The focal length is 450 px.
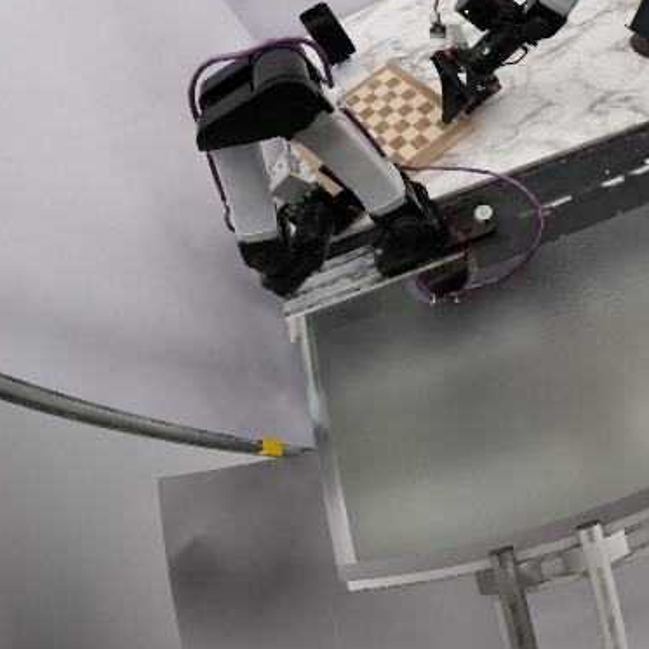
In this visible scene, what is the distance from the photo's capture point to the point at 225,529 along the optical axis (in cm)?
72.9

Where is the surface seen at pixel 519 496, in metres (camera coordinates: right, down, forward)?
(0.248, 0.236, 0.531)

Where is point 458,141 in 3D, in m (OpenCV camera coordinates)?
(0.239, -0.327, 0.739)

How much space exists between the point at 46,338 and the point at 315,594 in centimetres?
52.8

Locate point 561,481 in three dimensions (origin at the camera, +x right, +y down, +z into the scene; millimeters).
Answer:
(299, 215, 510)

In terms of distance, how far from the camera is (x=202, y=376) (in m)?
0.562

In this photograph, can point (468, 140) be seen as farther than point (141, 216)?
Yes

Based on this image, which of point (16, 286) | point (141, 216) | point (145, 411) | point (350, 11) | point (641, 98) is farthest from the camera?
point (350, 11)

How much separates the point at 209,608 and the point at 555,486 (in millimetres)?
615

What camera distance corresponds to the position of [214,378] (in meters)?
0.583

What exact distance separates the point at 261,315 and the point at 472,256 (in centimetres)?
35.2

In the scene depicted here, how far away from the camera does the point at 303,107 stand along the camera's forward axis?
383mm

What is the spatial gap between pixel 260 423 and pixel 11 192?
0.442m

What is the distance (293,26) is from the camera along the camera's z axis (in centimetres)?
105.7

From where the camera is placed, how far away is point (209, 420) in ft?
1.796

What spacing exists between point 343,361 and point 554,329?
32.6cm

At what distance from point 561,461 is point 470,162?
512 mm

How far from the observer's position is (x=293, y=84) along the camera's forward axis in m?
0.359

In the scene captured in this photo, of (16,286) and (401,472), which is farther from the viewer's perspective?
(401,472)

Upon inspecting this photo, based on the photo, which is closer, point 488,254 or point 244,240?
point 244,240

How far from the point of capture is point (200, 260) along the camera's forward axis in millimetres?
630

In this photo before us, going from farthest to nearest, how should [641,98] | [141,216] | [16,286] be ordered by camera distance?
1. [641,98]
2. [141,216]
3. [16,286]

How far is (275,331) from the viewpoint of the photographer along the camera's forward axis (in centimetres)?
76.7
